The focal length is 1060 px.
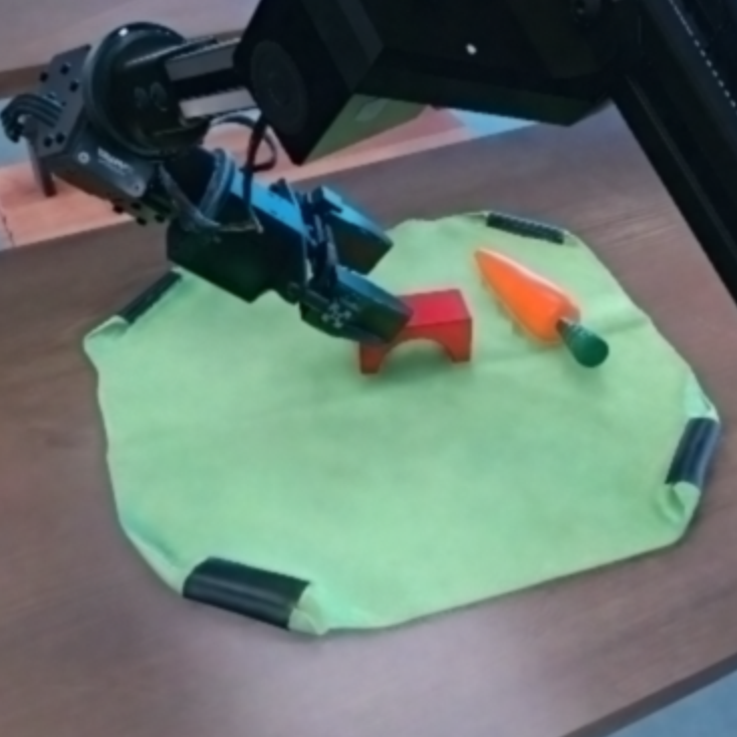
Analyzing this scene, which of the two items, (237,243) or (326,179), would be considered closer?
(237,243)

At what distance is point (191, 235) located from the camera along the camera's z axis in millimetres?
490

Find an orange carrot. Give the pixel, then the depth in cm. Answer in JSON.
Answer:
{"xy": [539, 296], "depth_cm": 56.6}

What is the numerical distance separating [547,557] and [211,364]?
0.21m

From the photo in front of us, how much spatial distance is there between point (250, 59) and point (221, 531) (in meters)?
0.28

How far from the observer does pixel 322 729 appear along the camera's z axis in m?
0.40

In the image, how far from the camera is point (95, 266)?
2.132 feet

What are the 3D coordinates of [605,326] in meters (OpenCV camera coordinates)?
(0.132, -0.023, 0.582)

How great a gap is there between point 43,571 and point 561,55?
34.3 cm

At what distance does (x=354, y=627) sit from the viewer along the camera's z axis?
429 millimetres

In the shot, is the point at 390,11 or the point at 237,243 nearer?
the point at 390,11

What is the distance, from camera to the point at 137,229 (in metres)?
0.68

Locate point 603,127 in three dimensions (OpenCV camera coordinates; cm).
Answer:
(17.3, -17.7, 77.7)

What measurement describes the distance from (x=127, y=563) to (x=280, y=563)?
0.223 ft

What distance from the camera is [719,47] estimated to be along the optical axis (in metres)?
0.20

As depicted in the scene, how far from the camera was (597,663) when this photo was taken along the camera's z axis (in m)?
0.41

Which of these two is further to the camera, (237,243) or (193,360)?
(193,360)

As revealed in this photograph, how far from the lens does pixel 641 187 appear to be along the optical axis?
0.71 metres
